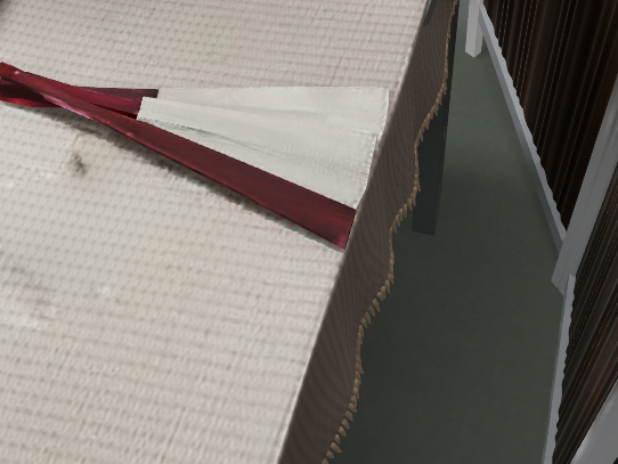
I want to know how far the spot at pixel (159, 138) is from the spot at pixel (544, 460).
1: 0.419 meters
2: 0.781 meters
2
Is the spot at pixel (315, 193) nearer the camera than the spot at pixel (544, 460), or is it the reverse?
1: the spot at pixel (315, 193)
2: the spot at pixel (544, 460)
1
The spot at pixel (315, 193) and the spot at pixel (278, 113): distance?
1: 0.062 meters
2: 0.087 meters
2
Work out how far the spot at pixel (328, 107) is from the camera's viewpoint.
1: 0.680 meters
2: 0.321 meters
1
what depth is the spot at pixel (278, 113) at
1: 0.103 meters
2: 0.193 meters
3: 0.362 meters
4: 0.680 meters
4
